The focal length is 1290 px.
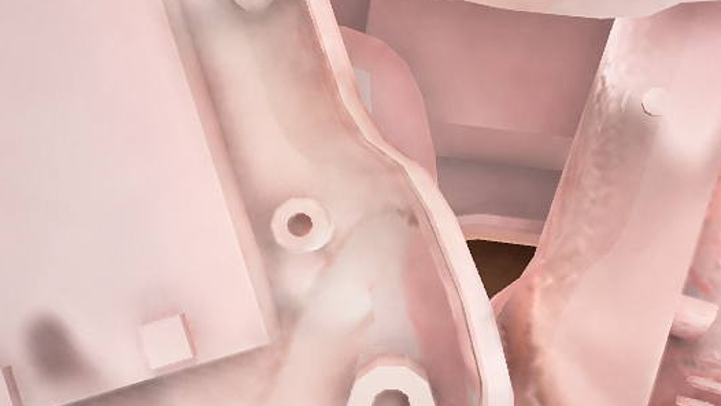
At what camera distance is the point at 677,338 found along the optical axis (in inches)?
4.17

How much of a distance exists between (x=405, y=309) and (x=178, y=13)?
0.094ft

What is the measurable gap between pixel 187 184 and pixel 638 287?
1.35 inches

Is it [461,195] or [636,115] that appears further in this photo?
[461,195]

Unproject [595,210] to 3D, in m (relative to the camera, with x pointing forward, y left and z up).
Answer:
(0.100, -0.018, -0.001)

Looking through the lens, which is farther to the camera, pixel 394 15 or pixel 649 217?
pixel 394 15

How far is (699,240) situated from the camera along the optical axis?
0.11 metres

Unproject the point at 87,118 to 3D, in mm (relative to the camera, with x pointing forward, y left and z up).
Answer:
(92, 19, 6)

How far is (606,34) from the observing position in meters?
0.13

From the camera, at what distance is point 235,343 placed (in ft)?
0.29

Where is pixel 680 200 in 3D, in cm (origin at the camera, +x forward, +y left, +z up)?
(9.8, -2.5, 0.0)

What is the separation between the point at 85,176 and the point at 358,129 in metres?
0.02

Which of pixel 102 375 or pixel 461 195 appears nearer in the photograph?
pixel 102 375

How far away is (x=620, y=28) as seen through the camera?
0.357 feet

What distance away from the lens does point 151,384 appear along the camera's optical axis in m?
0.10

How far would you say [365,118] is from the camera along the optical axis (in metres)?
0.09

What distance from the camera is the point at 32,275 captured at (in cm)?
9.1

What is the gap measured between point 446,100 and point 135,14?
0.05 metres

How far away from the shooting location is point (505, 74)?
132mm

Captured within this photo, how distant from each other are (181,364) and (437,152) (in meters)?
0.06

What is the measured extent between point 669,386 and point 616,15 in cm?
3.1
